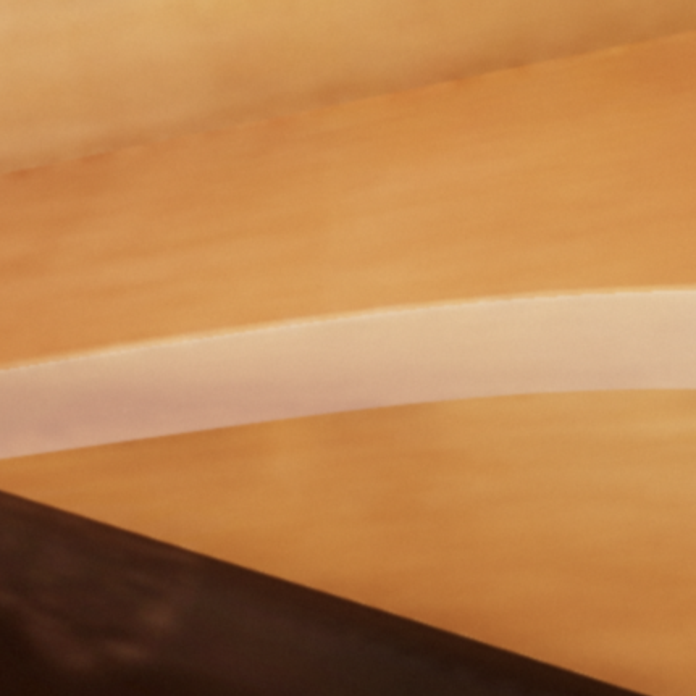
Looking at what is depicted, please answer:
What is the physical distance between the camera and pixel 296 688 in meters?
0.10

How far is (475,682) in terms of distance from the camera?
92mm

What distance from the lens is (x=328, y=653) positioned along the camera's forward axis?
0.10m

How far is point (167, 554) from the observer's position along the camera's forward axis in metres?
0.11

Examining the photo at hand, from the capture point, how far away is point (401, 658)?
0.10 metres

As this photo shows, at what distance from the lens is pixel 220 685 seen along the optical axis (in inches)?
3.87

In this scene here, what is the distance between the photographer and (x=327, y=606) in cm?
10.0

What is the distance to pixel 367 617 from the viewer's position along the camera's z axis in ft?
0.32

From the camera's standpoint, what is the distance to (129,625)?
0.344 feet

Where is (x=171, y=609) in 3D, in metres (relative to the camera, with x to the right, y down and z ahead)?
(-0.016, 0.023, 0.104)
